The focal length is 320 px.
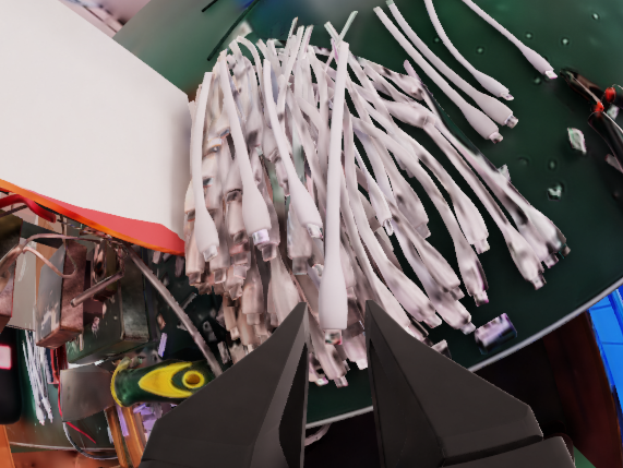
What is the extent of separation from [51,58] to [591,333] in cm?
72.5

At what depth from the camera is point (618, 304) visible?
0.275m

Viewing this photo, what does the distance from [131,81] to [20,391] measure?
645 mm

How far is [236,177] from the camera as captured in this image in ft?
0.587

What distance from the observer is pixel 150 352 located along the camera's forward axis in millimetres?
247

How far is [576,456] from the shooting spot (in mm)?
506

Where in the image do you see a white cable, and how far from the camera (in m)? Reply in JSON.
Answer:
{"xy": [331, 277], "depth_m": 0.140}

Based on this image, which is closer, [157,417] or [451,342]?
[451,342]

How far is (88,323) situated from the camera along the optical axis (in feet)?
0.780

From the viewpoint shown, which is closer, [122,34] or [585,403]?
[585,403]

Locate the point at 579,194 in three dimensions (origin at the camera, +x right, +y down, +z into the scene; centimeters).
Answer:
(16.0, -2.5, 14.1)

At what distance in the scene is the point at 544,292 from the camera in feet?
0.454

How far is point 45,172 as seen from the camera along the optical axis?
0.115 metres

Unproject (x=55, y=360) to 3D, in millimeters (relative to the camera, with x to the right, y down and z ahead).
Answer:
(-344, 164, 302)

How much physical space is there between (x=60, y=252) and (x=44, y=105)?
0.479 ft

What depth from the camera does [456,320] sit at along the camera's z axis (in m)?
0.147

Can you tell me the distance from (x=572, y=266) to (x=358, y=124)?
0.155m
